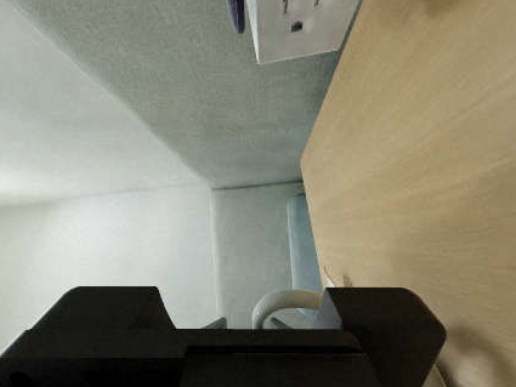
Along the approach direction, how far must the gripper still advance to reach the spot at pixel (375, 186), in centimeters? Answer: around 6.7 centimeters
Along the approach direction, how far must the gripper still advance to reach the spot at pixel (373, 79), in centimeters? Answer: around 7.9 centimeters
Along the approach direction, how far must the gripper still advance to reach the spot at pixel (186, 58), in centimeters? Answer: around 27.0 centimeters
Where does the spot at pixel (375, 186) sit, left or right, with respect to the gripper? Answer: right
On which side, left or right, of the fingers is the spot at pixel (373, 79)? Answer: right
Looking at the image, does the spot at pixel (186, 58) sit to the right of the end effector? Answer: no
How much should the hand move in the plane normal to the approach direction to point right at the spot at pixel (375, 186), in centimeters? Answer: 9.9 centimeters right, 6.9 centimeters up
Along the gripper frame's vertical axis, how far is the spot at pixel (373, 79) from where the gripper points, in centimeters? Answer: 14.3 centimeters up
